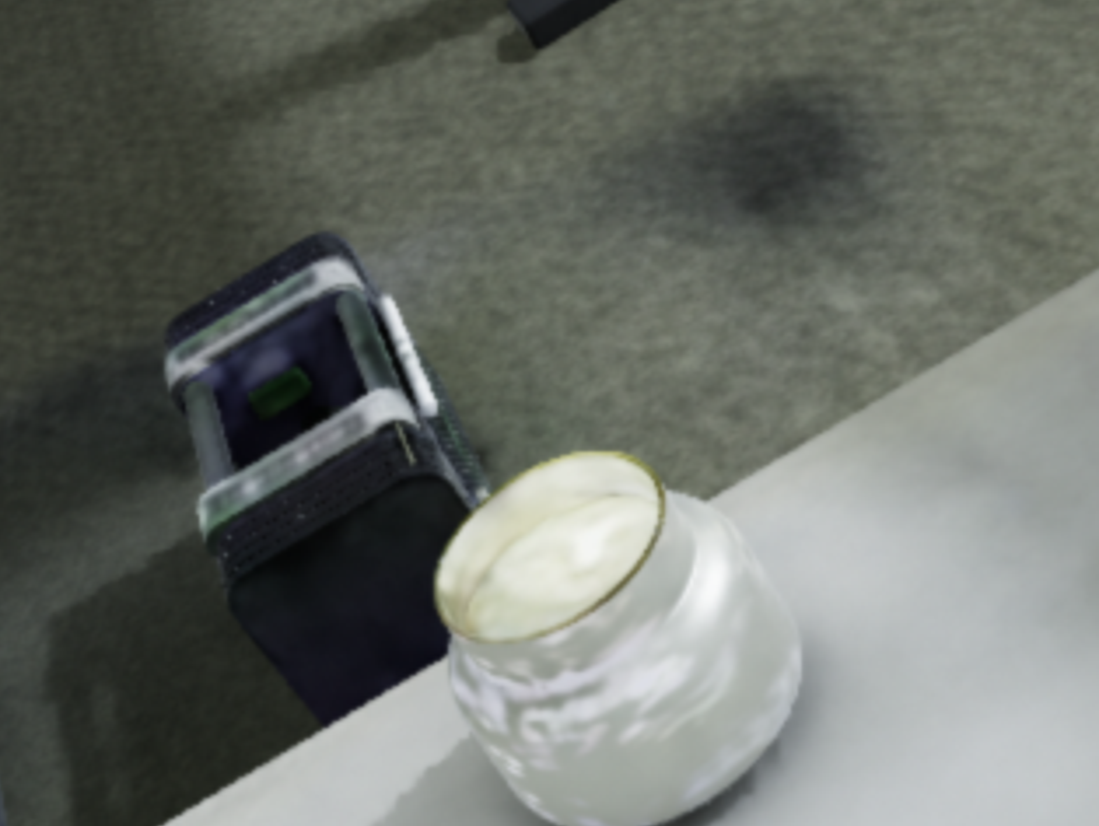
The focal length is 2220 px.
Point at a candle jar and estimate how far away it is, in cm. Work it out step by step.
Location: (589, 589)
Edge pixels: (506, 483), (716, 797)
Size in the image = sqrt((716 - 506)^2 + (797 - 483)^2) = 378 px
Physical size: about 9.1 cm
Distance from the camera = focal length * physical size / size in the image = 2220 * 9.1 / 378 = 53.4 cm
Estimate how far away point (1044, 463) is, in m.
0.544
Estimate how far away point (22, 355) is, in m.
1.881
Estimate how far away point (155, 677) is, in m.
1.464
